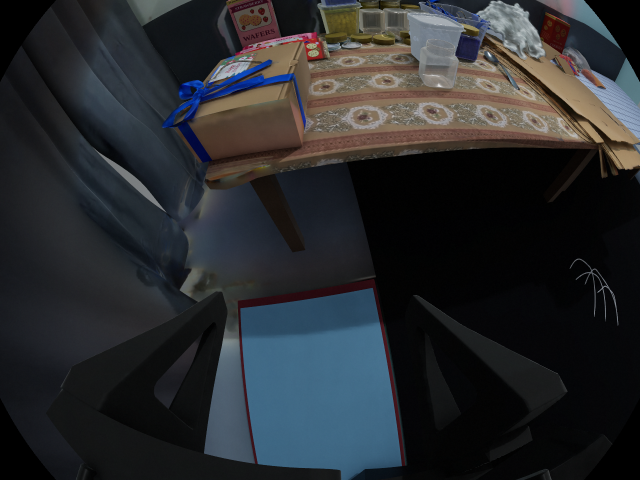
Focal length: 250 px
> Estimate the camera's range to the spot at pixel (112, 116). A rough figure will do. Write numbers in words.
Thirty-four centimetres
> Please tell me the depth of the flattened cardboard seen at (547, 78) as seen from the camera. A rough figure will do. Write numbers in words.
Thirty-six centimetres
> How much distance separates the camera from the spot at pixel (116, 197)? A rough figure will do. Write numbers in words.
Forty-one centimetres
